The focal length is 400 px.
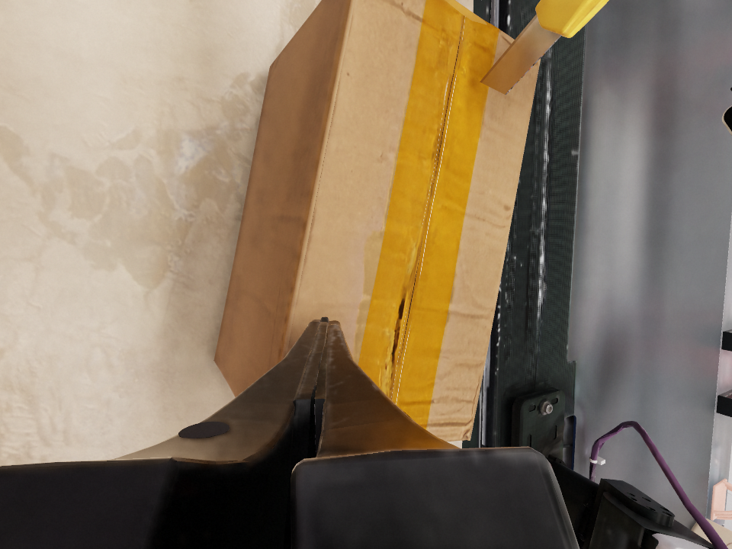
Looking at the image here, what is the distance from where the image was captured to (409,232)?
0.589 feet

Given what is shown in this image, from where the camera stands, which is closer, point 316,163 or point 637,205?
point 316,163

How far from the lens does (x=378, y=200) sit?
17.1 cm

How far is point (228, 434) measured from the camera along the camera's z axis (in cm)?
6.2

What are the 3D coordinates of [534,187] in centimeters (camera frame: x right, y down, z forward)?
(17.3, -9.0, 41.3)

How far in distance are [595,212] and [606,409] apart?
250 mm

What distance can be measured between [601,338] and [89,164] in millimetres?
534

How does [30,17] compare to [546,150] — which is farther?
[546,150]

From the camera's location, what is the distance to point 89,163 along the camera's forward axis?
0.235 metres

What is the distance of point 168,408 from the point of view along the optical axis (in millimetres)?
266

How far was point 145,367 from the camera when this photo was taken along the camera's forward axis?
25.8cm

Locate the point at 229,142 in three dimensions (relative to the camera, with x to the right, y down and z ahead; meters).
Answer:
(-0.093, -0.089, 0.271)

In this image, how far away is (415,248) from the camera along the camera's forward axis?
0.598ft

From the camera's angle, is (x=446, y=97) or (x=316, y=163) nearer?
(x=316, y=163)

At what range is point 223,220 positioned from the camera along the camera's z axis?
27.3 cm

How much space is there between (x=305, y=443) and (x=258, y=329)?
0.410 feet

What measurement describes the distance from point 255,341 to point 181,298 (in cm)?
10.0
